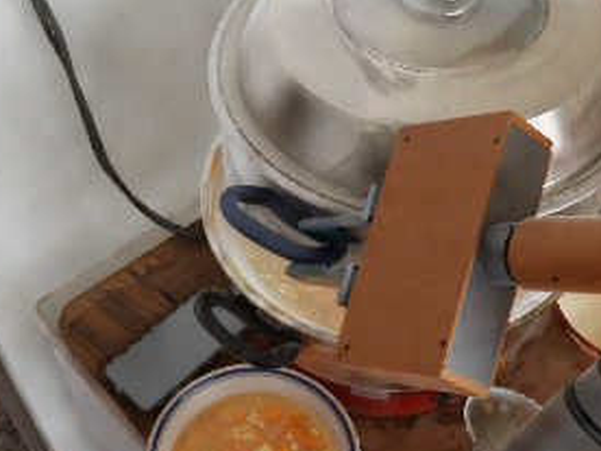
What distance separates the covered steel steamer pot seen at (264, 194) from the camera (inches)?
27.4
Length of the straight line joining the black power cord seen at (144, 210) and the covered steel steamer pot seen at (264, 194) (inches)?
14.6
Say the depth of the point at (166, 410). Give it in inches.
33.9
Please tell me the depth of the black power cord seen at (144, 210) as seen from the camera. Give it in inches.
40.7
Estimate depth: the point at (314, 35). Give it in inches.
27.2
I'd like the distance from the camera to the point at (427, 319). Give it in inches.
20.0
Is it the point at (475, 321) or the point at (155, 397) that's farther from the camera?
point at (155, 397)
